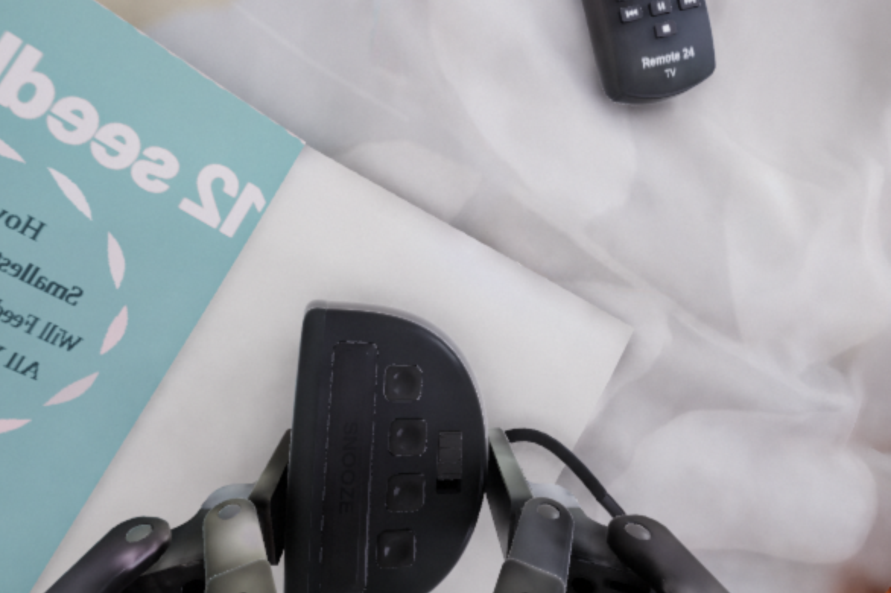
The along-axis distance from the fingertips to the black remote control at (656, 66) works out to 0.07 metres.
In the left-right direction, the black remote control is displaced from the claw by 0.12 metres to the right.
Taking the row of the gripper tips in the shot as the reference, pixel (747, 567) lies below it.
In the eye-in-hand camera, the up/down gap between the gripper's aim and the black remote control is 0.15 metres up.
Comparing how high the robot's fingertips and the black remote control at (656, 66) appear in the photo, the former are lower.
